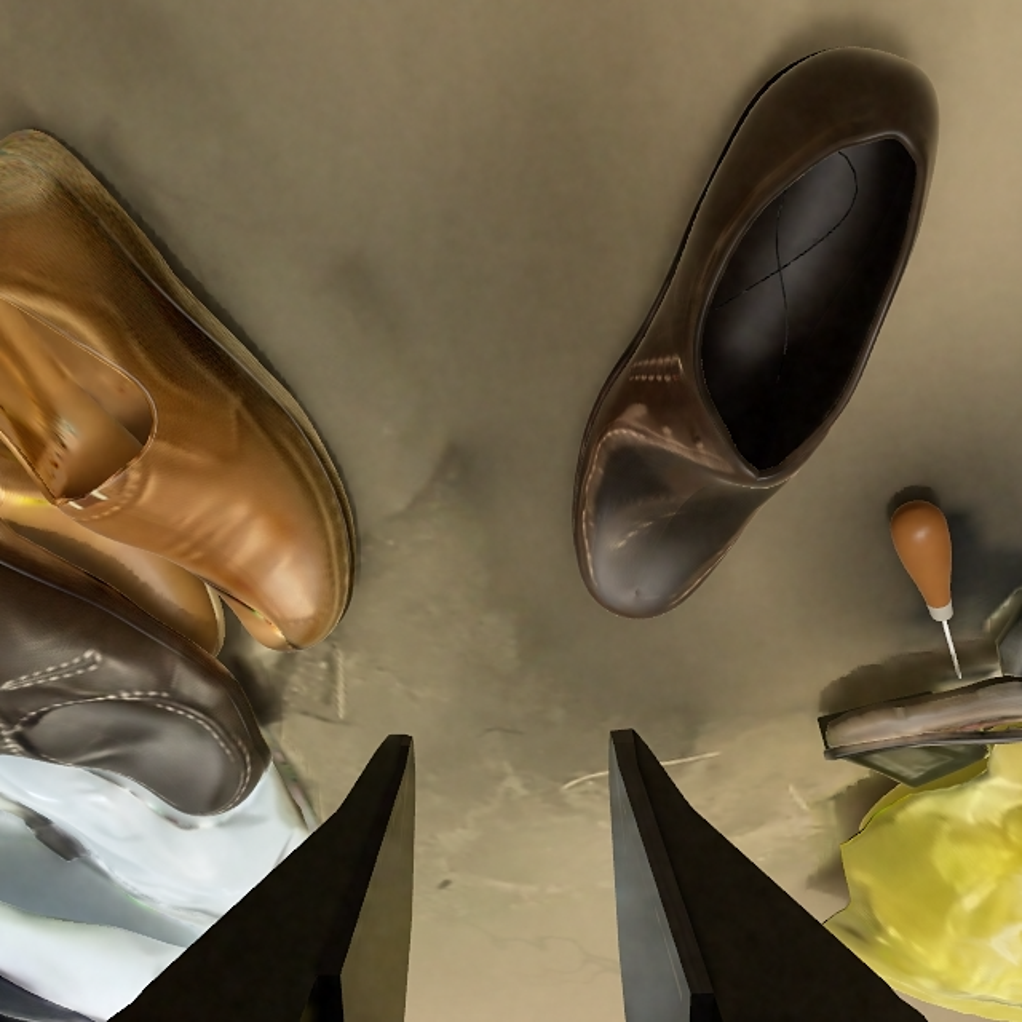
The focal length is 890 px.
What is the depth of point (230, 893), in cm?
53.9
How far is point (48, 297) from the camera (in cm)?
34.9
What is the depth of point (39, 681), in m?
0.431
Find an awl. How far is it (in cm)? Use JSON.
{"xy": [926, 556], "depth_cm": 43.3}
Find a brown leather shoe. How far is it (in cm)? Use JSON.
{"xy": [655, 427], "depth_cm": 36.6}
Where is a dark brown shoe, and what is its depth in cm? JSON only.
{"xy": [58, 625], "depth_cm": 43.0}
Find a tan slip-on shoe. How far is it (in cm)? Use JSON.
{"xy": [200, 412], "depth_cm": 38.7}
